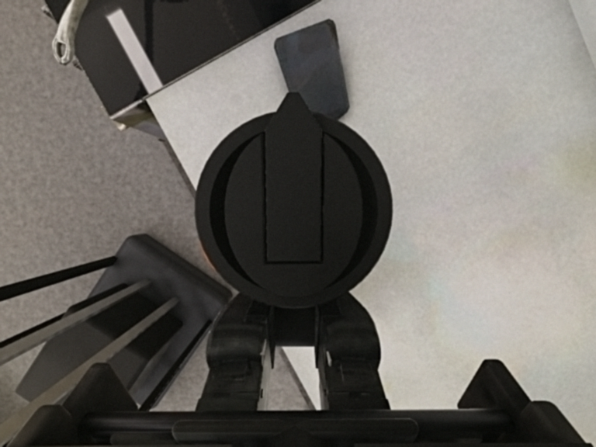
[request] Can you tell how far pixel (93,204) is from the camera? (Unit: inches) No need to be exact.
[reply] 48 in.
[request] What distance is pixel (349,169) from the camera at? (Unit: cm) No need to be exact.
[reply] 9 cm.
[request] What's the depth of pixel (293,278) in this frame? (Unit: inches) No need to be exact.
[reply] 4 in.
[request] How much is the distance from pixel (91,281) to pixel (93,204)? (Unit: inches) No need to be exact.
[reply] 15 in.
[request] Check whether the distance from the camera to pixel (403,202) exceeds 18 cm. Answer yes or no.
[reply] Yes.
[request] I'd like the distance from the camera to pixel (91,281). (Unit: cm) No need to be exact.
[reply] 125 cm.
